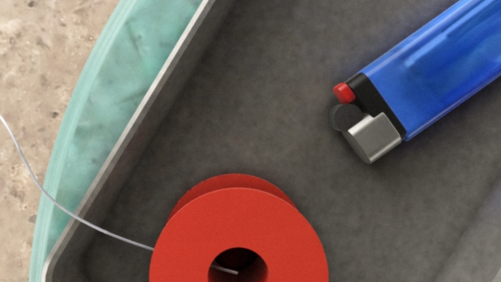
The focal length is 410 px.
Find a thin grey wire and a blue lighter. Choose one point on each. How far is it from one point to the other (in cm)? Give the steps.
Thin grey wire: pixel (46, 194), depth ≈ 11.7 cm
Blue lighter: pixel (413, 100), depth ≈ 12.1 cm
Difference in the image plane ≈ 11.0 cm
Depth difference = 12.1 - 11.7 = 0.4 cm
Straight-line distance = sqrt(difference in the image plane^2 + depth difference^2) = sqrt(11.0^2 + 0.4^2) = 11.0 cm
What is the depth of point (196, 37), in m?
0.119
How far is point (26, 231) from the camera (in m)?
0.601
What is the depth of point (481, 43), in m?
0.120
